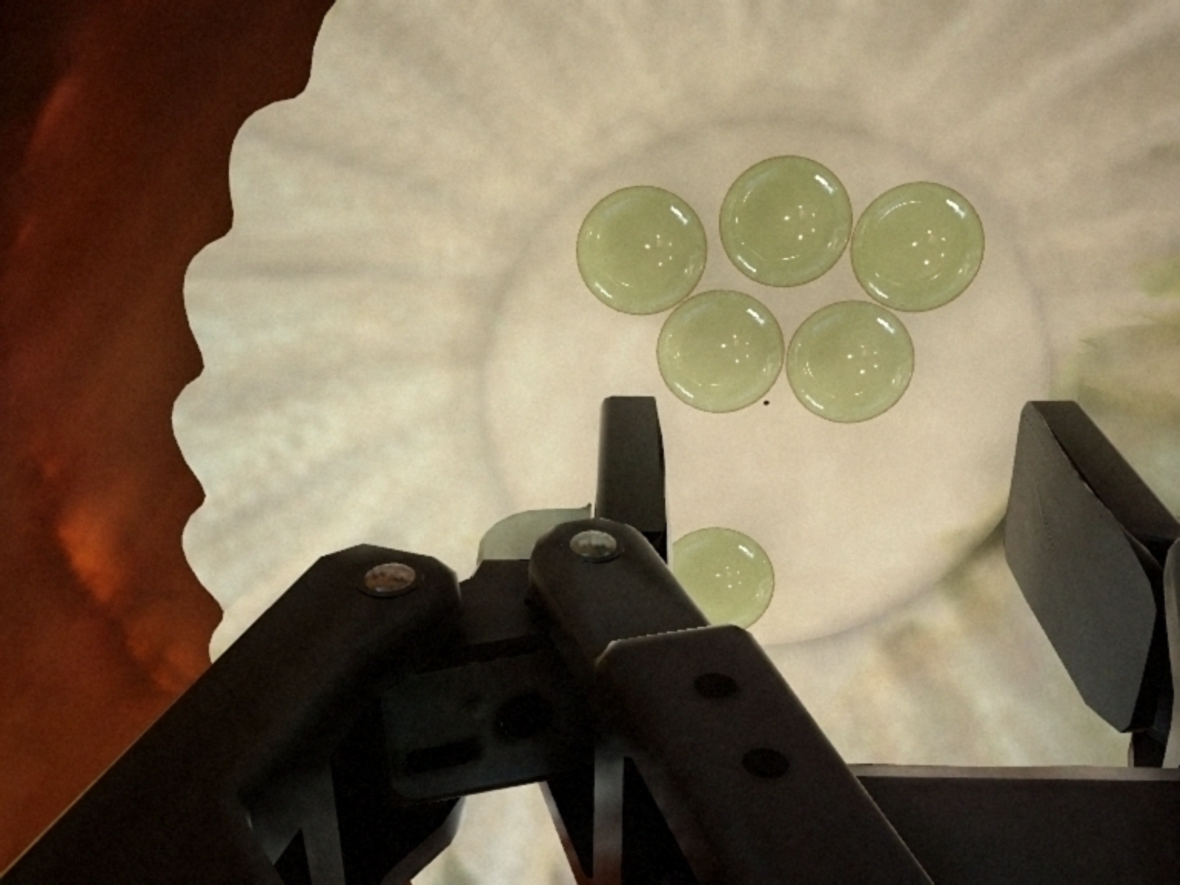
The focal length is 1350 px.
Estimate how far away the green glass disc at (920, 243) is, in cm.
18.7
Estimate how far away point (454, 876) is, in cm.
19.5
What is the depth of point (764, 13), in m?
0.174
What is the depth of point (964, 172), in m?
0.196
